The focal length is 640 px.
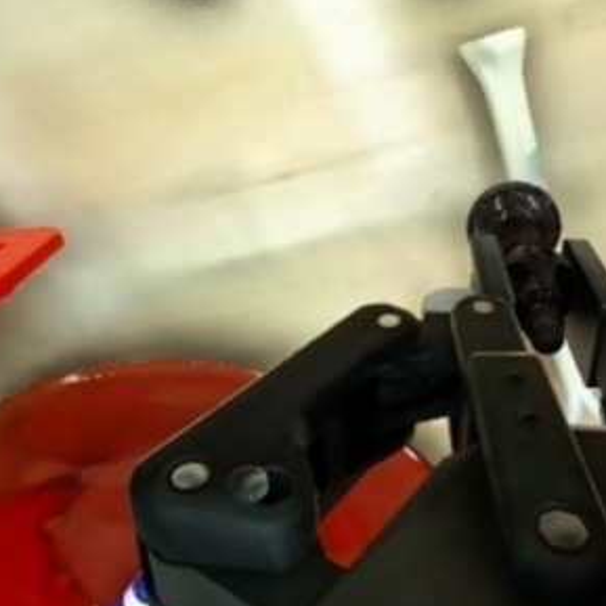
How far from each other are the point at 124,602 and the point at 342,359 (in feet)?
0.96

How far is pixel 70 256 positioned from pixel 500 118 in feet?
0.59

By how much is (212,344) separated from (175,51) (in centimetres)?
12.2

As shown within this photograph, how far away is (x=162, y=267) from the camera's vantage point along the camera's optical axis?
279 millimetres

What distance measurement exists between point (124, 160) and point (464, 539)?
217 millimetres

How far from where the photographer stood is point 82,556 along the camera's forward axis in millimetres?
360

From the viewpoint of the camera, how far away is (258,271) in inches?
10.76

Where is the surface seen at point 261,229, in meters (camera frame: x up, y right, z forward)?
(0.031, -0.015, 0.264)

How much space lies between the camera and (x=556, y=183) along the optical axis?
0.775 feet

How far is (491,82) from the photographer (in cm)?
20.5

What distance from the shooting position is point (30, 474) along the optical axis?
321mm

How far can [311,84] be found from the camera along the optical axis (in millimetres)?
234

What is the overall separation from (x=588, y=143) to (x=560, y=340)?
0.431ft

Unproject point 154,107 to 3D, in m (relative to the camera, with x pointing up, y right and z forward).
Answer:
(0.073, -0.052, 0.247)

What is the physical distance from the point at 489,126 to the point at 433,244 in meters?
0.05

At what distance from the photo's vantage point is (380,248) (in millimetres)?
261

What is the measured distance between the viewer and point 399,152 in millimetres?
240

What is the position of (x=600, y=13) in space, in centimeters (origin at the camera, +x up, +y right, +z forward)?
(10.2, 10.5, 20.5)
